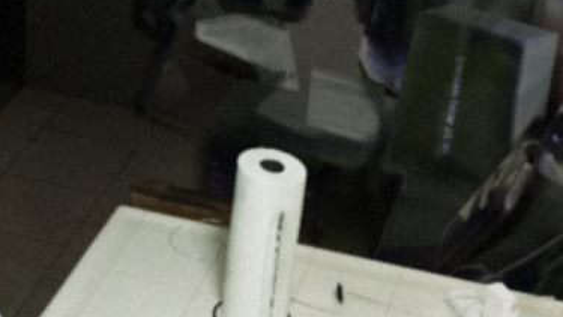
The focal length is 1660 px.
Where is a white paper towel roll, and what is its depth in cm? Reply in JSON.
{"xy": [252, 221], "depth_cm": 252.9}
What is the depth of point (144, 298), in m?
2.694
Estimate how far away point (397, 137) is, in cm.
421.0
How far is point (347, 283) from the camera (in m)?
2.810
